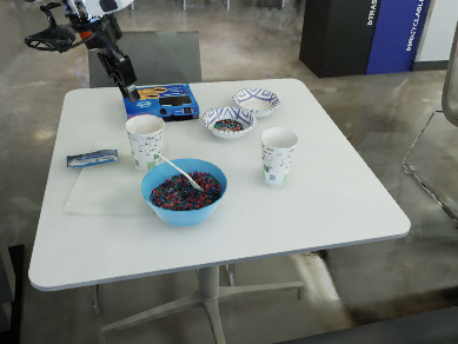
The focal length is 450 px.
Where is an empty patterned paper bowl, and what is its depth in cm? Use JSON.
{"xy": [263, 105], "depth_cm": 136.6}
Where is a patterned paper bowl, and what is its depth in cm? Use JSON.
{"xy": [236, 112], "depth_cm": 127.1}
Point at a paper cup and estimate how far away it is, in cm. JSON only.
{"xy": [272, 143], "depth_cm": 105.4}
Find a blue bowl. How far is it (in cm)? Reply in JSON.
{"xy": [194, 218], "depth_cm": 88.1}
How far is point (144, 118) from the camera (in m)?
1.04
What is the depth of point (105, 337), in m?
1.50
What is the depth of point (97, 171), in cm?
103.5
